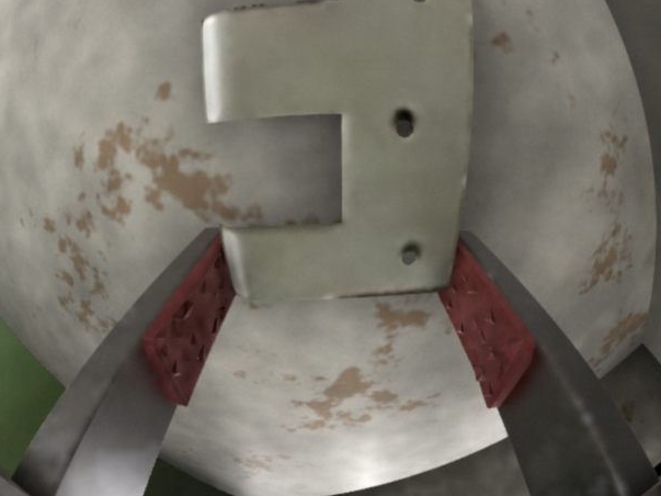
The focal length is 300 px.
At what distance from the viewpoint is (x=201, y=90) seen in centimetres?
7.1

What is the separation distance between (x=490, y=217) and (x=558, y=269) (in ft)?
0.147

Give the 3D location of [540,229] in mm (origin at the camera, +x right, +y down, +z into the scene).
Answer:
(75, -7, 88)

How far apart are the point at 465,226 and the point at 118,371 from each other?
0.310 ft

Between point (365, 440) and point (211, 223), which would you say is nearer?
point (211, 223)

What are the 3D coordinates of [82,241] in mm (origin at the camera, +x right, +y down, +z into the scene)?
(-101, -3, 92)

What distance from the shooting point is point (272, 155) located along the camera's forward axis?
7.9 centimetres

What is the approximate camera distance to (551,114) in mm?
70

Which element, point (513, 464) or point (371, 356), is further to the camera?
point (513, 464)

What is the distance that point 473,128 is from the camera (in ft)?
0.245

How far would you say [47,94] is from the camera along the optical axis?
0.065m

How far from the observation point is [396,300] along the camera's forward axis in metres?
0.100

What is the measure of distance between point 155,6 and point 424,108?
0.085 m

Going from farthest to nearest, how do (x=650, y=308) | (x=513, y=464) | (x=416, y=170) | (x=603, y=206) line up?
1. (x=513, y=464)
2. (x=650, y=308)
3. (x=603, y=206)
4. (x=416, y=170)

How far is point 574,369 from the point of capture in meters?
0.028

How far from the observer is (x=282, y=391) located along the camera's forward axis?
12.4 centimetres

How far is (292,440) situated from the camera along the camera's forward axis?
14.6 cm

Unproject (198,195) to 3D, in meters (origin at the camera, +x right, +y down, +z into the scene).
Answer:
(-0.040, -0.016, 0.085)

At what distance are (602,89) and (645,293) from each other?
0.127 meters

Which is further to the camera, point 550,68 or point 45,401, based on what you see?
point 45,401

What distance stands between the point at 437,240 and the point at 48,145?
0.138m

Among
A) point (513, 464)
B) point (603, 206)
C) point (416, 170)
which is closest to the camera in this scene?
point (416, 170)

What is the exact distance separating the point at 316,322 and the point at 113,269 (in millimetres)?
84
